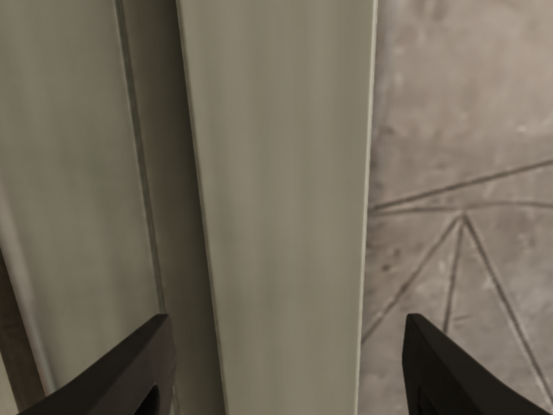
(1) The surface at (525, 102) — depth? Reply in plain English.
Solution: About 134 millimeters from the camera.
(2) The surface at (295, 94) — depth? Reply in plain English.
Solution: About 109 millimeters from the camera.
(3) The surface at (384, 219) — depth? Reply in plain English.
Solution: About 148 millimeters from the camera.
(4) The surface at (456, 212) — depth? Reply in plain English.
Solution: About 148 millimeters from the camera.
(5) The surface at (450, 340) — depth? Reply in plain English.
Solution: About 95 millimeters from the camera.
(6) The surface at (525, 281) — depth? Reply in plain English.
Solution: About 161 millimeters from the camera.
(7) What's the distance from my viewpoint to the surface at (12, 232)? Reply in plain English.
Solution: Its depth is about 134 millimeters.
